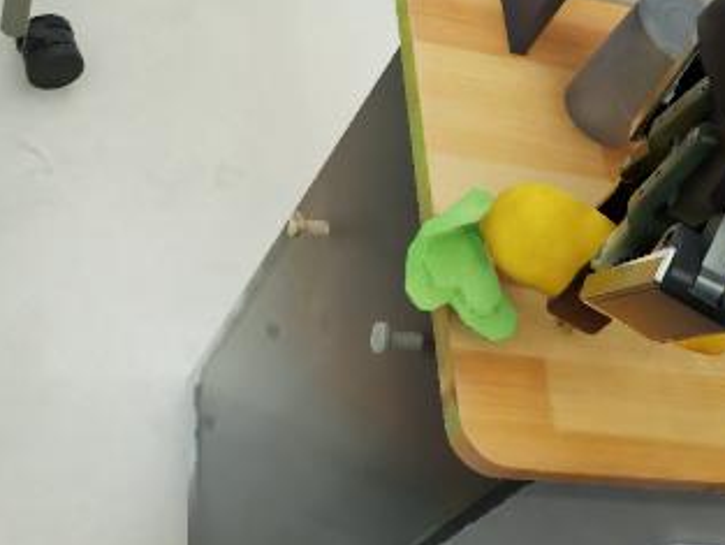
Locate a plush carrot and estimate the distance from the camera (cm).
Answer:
[547,240], 43.2 cm

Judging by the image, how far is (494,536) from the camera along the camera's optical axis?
1.870ft

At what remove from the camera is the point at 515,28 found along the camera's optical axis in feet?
1.79

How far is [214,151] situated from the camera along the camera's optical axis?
46.43 inches

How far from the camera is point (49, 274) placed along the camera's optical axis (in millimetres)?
1047

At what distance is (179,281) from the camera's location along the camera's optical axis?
1094 millimetres

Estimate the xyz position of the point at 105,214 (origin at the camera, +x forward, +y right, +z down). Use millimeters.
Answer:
(1098, -238, -54)

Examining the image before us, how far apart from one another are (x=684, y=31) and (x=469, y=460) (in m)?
0.20

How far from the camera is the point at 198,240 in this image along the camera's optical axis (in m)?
1.12

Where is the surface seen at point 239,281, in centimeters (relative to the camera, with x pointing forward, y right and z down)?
(111.8, -11.5, 0.9)

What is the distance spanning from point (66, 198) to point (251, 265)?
183mm

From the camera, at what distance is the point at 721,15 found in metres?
0.35

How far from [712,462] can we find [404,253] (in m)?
0.21

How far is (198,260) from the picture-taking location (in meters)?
1.11
